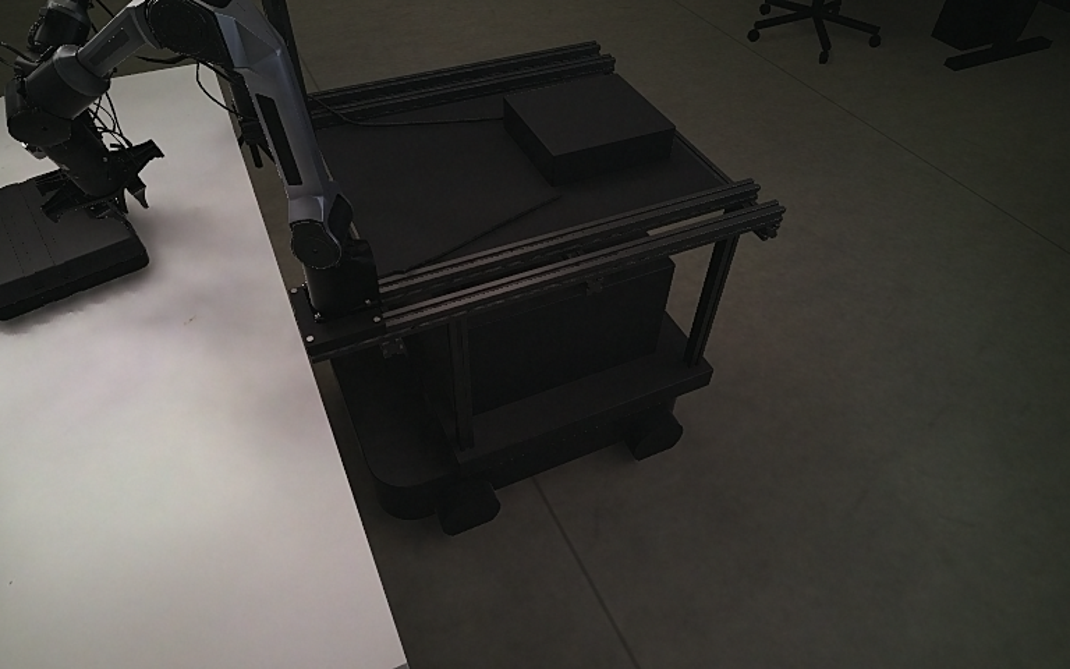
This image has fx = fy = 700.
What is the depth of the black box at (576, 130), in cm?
135.2
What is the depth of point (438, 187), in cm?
128.1
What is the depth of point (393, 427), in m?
1.569
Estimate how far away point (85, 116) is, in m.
1.020
